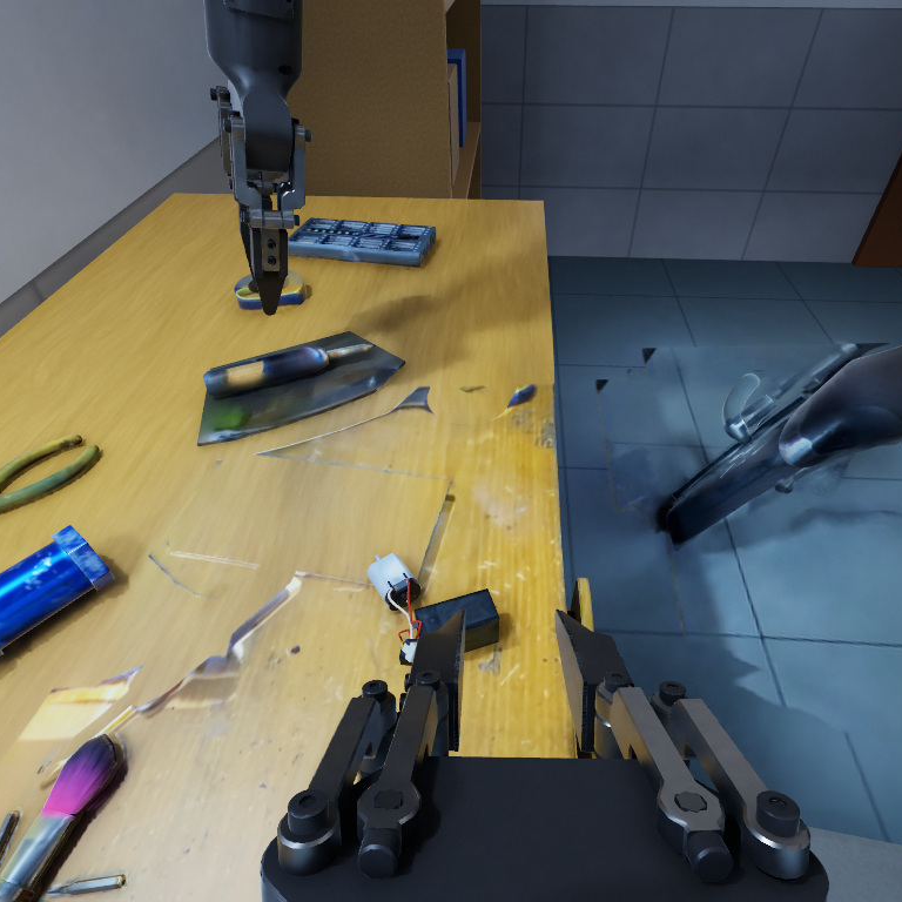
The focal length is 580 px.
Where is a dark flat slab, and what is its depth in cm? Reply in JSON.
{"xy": [342, 385], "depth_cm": 45.1}
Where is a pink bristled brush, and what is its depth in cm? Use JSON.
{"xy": [88, 781], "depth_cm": 24.0}
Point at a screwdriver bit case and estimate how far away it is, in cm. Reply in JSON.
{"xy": [315, 236], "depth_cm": 63.0}
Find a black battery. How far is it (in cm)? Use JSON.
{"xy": [478, 607], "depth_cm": 28.6}
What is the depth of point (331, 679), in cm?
28.5
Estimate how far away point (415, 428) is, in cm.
42.1
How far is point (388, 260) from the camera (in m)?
0.602
